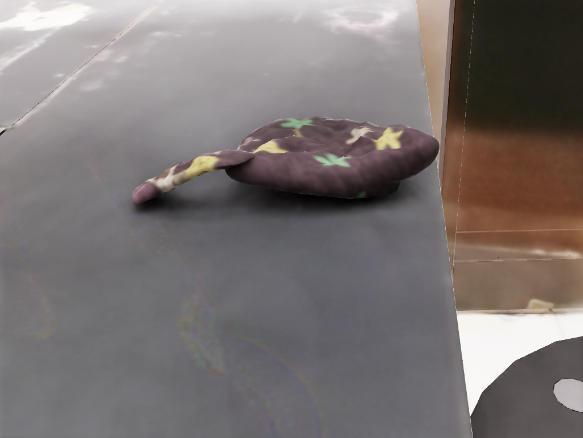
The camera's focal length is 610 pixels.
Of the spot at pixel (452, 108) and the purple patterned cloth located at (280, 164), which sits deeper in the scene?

The spot at pixel (452, 108)

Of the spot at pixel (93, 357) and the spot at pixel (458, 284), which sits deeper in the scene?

The spot at pixel (458, 284)

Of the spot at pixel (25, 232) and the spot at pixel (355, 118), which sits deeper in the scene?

The spot at pixel (355, 118)

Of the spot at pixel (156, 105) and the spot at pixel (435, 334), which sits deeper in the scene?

The spot at pixel (156, 105)

